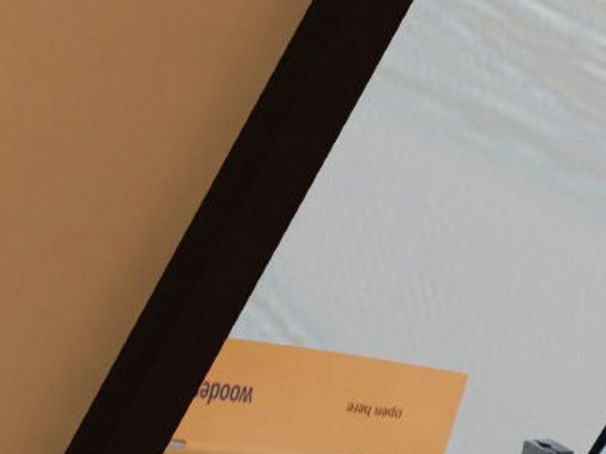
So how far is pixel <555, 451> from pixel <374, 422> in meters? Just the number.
0.21
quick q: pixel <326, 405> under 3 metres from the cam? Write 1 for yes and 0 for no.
1
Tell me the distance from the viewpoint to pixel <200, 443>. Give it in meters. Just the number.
2.19
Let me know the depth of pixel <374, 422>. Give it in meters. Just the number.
2.33
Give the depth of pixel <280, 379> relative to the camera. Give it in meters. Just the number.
2.24
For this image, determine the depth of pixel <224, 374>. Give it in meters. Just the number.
2.20
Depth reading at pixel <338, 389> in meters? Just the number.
2.29
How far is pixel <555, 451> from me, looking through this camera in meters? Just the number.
2.14
